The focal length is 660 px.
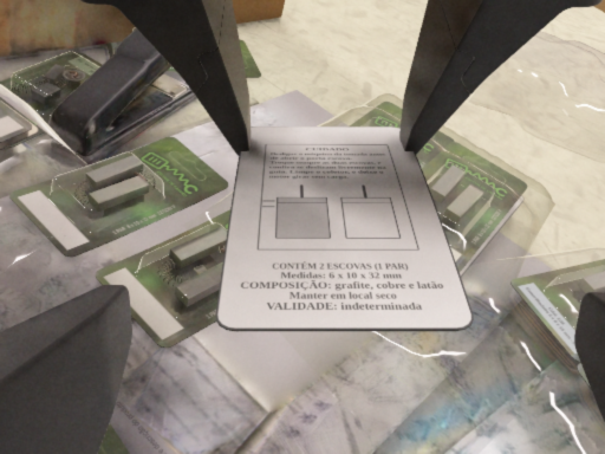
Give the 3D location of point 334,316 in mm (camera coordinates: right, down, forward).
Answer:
(7, 19, 140)

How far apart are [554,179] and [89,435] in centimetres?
44.1

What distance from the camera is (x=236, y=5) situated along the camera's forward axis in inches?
20.51

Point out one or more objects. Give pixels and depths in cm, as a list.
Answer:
- green blister card (123, 206): 33.8 cm

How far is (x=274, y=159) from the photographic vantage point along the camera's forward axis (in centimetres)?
20.2

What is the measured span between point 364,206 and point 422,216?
0.016 m

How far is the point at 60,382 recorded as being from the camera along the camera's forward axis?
8.4cm

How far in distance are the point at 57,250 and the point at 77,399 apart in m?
0.245

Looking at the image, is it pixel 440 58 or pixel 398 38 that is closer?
pixel 440 58

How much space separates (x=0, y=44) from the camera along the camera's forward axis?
42.1 centimetres

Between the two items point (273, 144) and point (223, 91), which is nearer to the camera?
point (223, 91)

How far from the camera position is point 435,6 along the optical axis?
0.184m

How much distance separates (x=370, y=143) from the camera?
213mm

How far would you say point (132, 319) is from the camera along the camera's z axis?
29.8 cm

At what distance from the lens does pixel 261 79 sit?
1.585 feet

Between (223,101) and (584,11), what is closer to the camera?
(223,101)

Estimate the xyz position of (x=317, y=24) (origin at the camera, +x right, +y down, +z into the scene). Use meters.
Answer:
(0.013, -0.176, 0.572)

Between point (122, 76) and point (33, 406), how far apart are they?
0.327 meters
